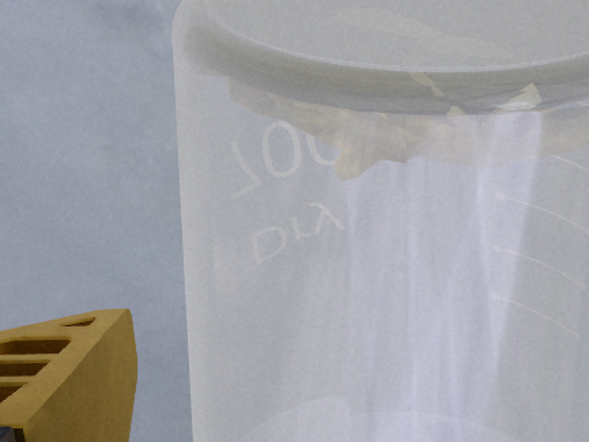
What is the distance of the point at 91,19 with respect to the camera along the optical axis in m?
0.25

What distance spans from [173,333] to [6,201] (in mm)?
60

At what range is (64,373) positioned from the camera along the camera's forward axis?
5.44 inches

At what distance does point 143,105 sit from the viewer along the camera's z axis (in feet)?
0.84

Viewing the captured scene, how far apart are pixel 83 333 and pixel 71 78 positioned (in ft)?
0.38

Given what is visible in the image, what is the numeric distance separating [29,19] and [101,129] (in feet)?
0.11

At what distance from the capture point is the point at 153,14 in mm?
241

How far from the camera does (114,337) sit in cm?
16.7

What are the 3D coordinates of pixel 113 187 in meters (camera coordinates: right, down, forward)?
(-0.048, -0.009, 0.273)

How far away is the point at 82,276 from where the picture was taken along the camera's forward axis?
11.60 inches

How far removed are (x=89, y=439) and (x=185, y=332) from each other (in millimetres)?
143

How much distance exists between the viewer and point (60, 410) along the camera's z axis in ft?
0.44

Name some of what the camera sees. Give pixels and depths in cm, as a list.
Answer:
- clear jar (408, 199): 14.1 cm

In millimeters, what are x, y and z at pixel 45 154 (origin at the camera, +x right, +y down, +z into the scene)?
(-66, -18, 276)

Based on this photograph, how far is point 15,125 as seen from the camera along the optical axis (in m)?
0.27
